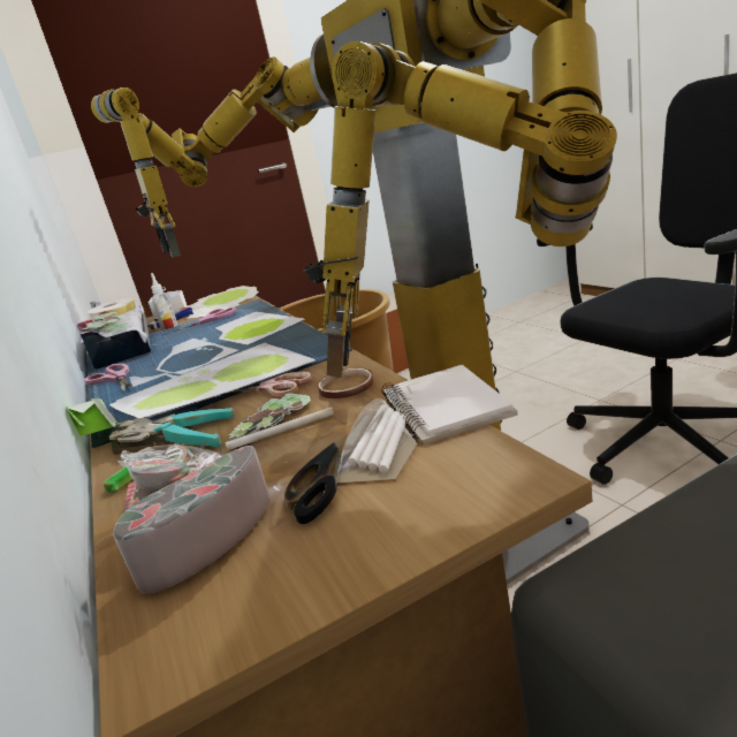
How far does the camera sit from the office chair at 693,203, in mm? -> 1753mm.
How far does the camera sit from the brown tape ring at 347,372, in mm? -> 932mm.
How far does the camera sit from the teal-handled pliers at 136,432, in mm? -> 829mm.
How far does the camera sit from the spiral notebook at 425,399, in mm? -> 766mm.
